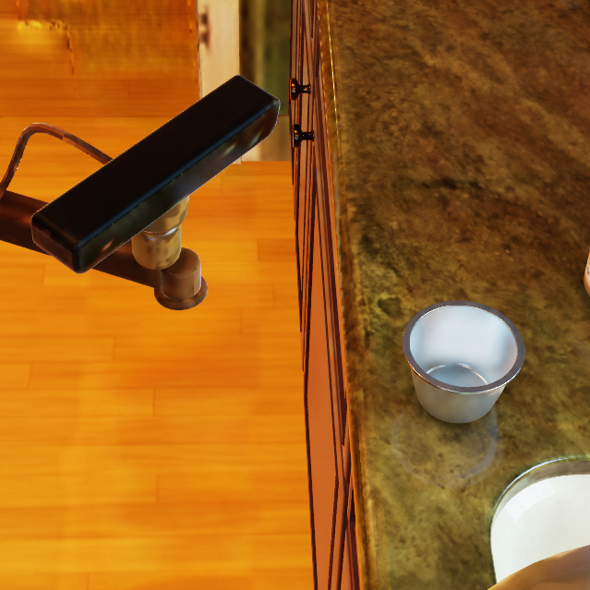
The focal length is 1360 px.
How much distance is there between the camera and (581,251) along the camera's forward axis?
3.781 feet

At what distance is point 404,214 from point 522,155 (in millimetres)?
138

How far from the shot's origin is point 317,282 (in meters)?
1.630

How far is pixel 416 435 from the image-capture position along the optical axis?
1.014 metres

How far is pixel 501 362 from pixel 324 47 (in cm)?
45.9

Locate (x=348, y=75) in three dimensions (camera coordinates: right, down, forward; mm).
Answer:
(52, -212, 1312)

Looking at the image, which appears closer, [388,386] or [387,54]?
[388,386]

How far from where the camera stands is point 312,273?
5.682 feet

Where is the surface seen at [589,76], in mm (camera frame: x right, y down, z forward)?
(287, -213, 1320)

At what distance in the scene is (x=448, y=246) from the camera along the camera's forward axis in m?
1.154

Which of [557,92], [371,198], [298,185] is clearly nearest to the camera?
[371,198]

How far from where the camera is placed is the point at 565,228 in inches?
46.13

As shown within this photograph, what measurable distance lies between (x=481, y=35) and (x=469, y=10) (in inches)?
1.70

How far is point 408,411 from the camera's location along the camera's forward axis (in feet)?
3.379

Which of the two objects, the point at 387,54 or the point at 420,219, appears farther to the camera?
the point at 387,54

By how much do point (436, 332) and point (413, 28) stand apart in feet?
1.454

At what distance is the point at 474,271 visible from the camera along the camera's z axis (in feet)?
3.718
